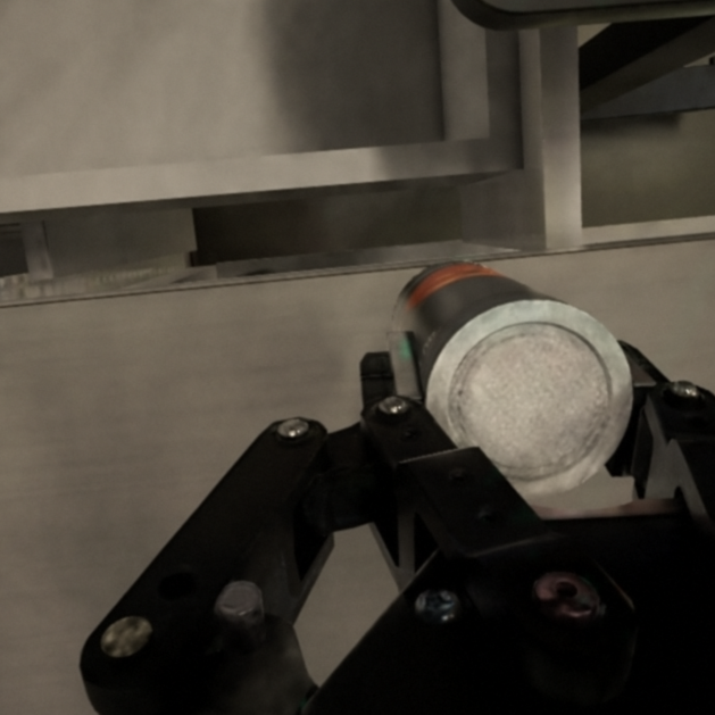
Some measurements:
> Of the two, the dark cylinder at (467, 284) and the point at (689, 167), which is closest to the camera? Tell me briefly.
It's the dark cylinder at (467, 284).
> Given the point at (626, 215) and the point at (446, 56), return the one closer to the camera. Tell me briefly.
Pretty sure it's the point at (446, 56).
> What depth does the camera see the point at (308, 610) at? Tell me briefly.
That's 0.29 m.
